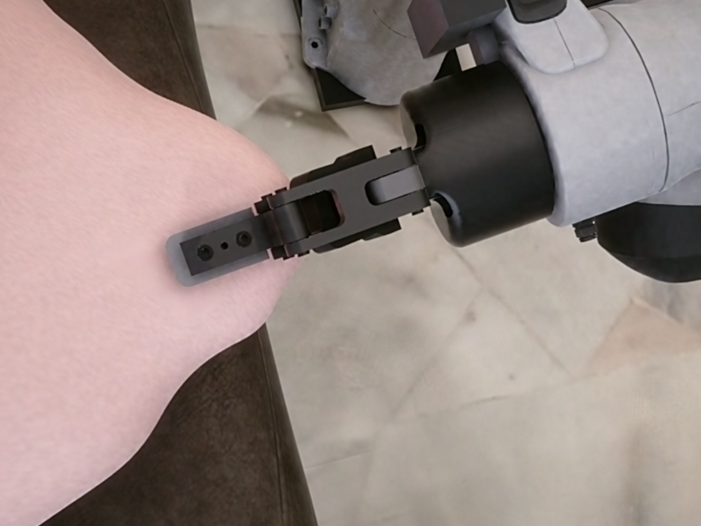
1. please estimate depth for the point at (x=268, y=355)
~26.0 inches
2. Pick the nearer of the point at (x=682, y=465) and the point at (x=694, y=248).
the point at (x=694, y=248)
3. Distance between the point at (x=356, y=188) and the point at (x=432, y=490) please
~29.3 inches
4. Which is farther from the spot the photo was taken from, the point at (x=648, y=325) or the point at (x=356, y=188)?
the point at (x=648, y=325)
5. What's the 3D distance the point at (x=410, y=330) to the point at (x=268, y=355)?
~17.9 inches
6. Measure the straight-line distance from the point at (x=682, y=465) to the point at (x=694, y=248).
~27.3 inches
